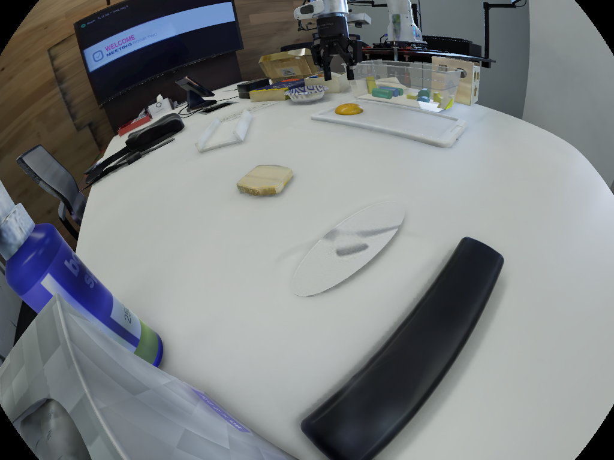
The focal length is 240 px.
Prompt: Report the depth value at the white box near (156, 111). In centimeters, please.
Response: Approximately 131.2 centimeters.

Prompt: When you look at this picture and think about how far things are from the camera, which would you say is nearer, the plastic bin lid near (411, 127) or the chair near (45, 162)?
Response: The plastic bin lid.

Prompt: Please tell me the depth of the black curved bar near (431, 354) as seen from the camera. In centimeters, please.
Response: Approximately 12.1 centimeters.

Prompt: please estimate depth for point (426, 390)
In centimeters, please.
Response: Approximately 10.6 centimeters.

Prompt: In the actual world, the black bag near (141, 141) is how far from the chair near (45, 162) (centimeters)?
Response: Approximately 81.5 centimeters.

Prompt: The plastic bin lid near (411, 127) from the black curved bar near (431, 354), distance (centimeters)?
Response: Approximately 43.9 centimeters.

